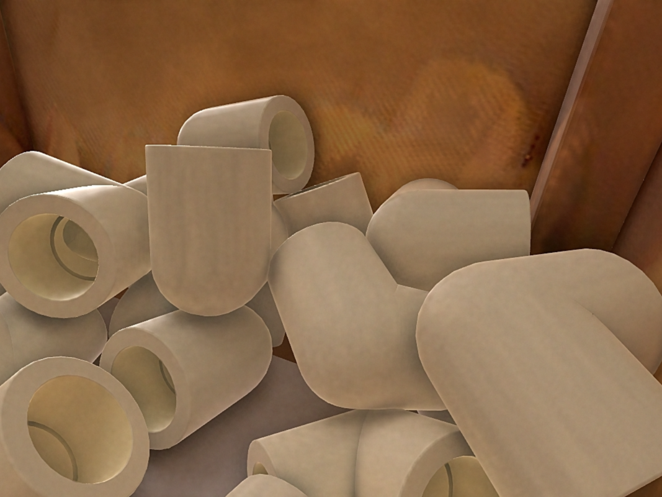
* **depth to the white pipe fitting located at <201, 191>:** 4.2 in.
* **depth to point <180, 243>:** 4.3 in.
* **depth to point <92, 320>:** 5.3 in.
* **depth to point <587, 402>:** 2.6 in.
* **depth to point <651, 432>:** 2.4 in.
